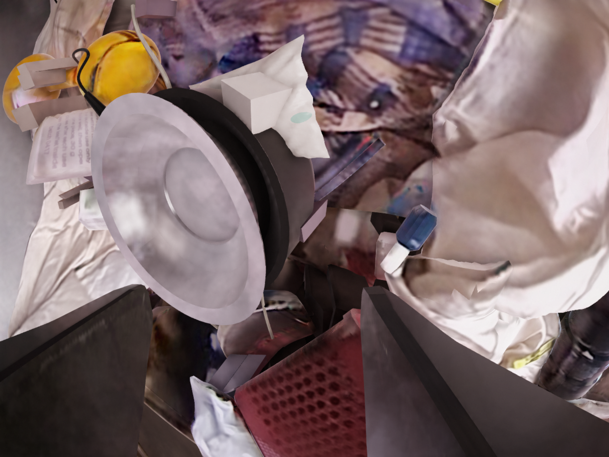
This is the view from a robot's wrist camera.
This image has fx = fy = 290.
Input: Straight-line distance, pixel <307, 212> to the small dark blue block at <417, 223>?
Output: I'd say 64 millimetres.
Input: So how far away from us is the white plastic packet at <275, 76> in this picture?
Output: Roughly 135 millimetres from the viewpoint.
Input: which is deeper the silver cone at <203, 213> or the small dark blue block at <417, 223>
Output: The silver cone is further away.
Input: Is pixel <163, 225> less than 400 millimetres from the camera? (yes/no)
Output: yes
Input: Which one is closer up, pixel <193, 408> or pixel <307, 212>?
Output: It looks like pixel <307, 212> is nearer.
Input: I need to know: is pixel <407, 40> over 290 millimetres from the camera? (yes/no)
Output: no
